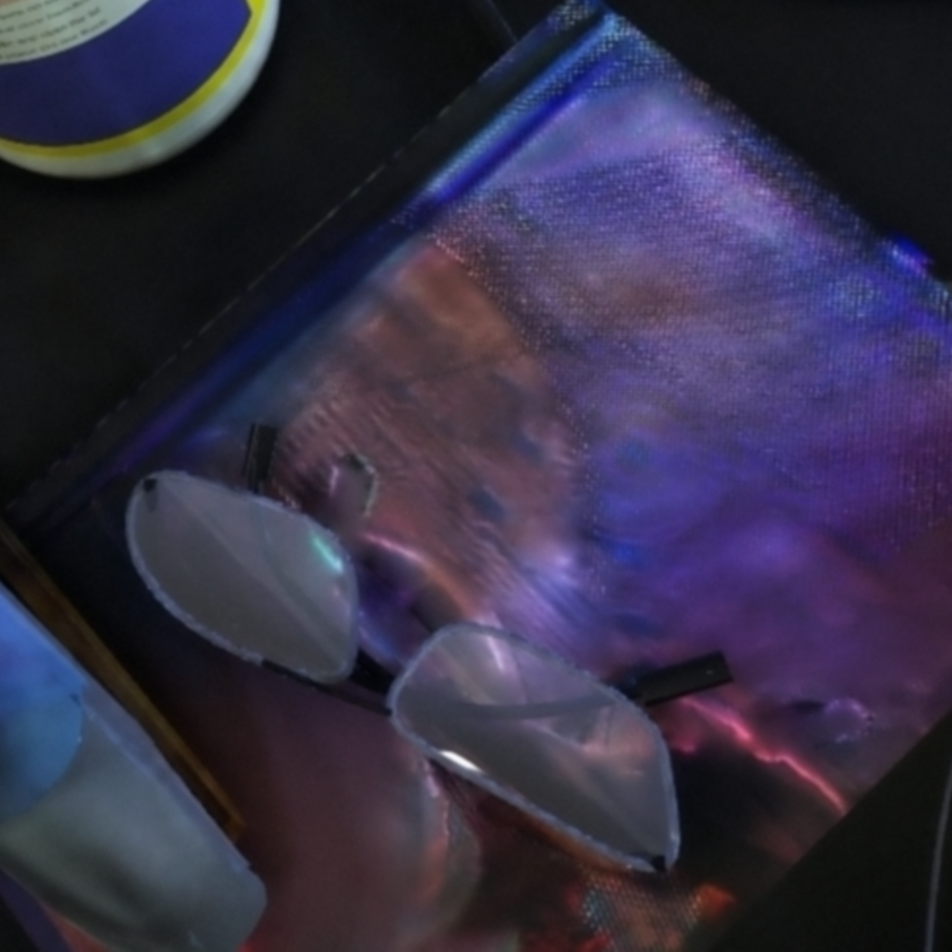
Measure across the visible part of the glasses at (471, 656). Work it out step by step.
True size ≈ 12.3 cm
Endpoints: (135, 488), (669, 756)
Size in pixels = √((669 − 135)² + (756 − 488)²) = 597 px
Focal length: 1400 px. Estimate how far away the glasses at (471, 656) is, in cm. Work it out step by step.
Depth = focal length × true size / size in pixels = 1400 × 12.3 / 597 = 28.8 cm
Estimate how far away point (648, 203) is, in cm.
32.3
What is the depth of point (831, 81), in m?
0.38
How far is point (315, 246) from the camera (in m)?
0.34
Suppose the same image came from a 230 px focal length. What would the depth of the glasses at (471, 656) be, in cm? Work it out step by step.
Depth = focal length × true size / size in pixels = 230 × 12.3 / 597 = 4.7 cm
